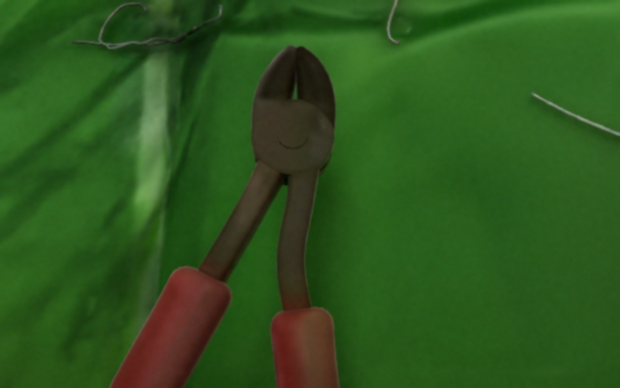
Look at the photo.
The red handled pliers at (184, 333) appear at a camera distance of 10.0 cm.
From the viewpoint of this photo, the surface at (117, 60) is 22.0 cm away.
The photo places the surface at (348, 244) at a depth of 15.6 cm.
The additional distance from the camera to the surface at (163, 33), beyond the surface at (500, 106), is 5.5 cm.
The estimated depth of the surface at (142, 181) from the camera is 20.2 cm.
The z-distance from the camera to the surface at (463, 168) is 16.4 cm.
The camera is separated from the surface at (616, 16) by 18.3 cm.
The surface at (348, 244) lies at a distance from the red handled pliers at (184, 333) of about 7.1 cm.
